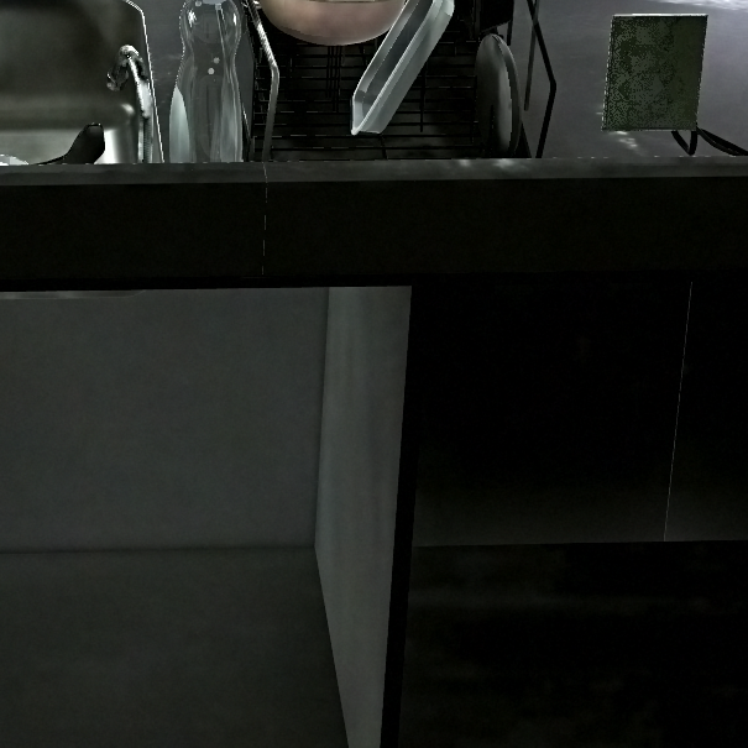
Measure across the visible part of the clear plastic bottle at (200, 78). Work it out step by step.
Actual size ≈ 6.0 cm
Opposite edges: (176, 78), (237, 80)
Apparent size = √((237 − 176)² + (80 − 78)²) = 61 px
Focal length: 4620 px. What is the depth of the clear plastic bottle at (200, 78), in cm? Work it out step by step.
Depth = focal length × actual size / apparent size = 4620 × 6.0 / 61 = 454.4 cm
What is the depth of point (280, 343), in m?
5.134
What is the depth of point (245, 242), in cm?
434.4
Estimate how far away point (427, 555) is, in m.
5.275
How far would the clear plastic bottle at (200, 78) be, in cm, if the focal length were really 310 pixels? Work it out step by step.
Depth = focal length × actual size / apparent size = 310 × 6.0 / 61 = 30.5 cm
